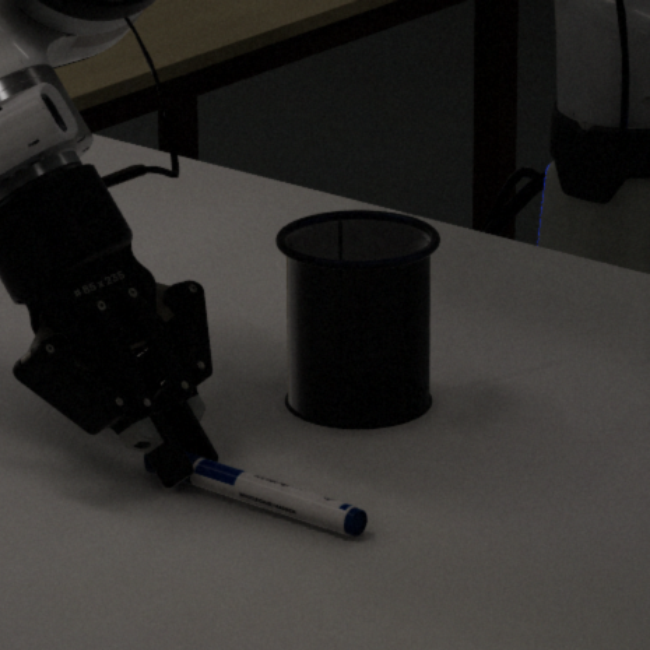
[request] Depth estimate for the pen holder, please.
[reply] 1.9 meters
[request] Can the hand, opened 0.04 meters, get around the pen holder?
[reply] No
